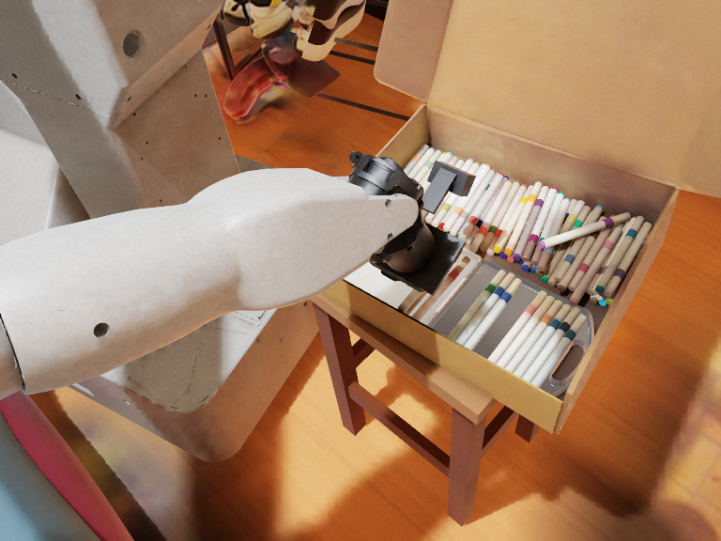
- depth from camera for the white marker @ <560, 347>
A: 1872 millimetres
B: 740 millimetres
C: 2978 millimetres
D: 1177 millimetres
- B
- What depth would a depth sensor at the camera report for the stool @ <470, 446>?
A: 1199 millimetres
B: 586 millimetres
C: 838 millimetres
- C
- the depth at the point at <575, 81>?
A: 262 millimetres
B: 803 millimetres
C: 459 millimetres
D: 1407 millimetres
- B
- Calculate the distance from the point at <180, 295> to the stool @ <470, 446>.
A: 1051 millimetres
B: 505 millimetres
- B
- Find the distance between the point at <180, 295> and the camera.
A: 89 millimetres
B: 265 millimetres
C: 154 millimetres
D: 457 millimetres
- D
- How much extra distance from the camera does the point at <192, 392> have compared with the point at <513, 232>?
A: 320 millimetres
B: 159 millimetres
- B
